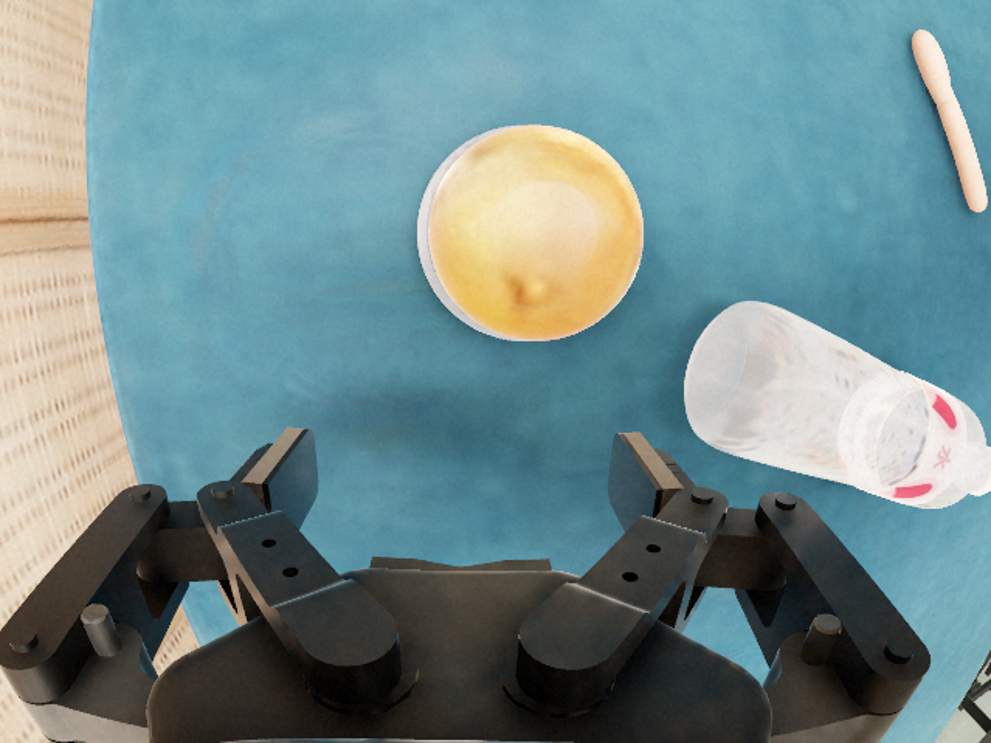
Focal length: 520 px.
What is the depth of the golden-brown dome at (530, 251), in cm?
17.0
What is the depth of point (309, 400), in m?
0.21
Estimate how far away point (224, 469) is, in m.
0.22
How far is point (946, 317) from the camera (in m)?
0.22
